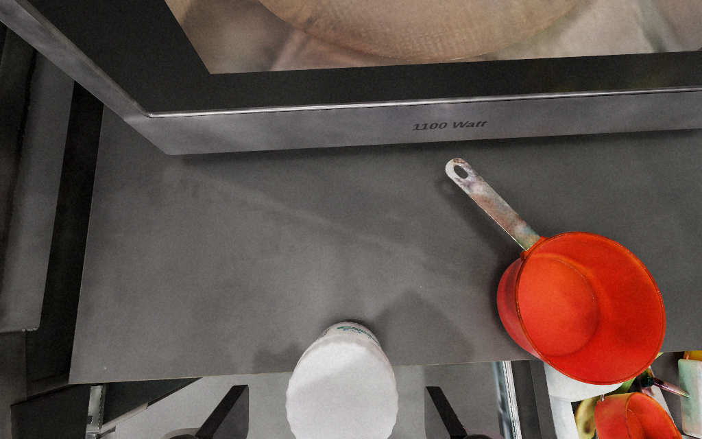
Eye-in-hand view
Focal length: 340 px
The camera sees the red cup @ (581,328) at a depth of 0.255 metres.
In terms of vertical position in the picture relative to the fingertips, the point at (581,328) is further up.
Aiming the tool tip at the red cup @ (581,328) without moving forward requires 0.179 metres right and 0.001 metres up.
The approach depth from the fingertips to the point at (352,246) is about 0.122 metres.
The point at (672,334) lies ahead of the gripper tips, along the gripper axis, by 0.105 metres.
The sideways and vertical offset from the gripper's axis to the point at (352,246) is 0.007 metres right and 0.061 metres up.
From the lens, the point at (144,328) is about 0.263 metres away.
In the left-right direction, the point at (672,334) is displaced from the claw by 0.251 metres right.
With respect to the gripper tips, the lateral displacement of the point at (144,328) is 0.155 metres left.
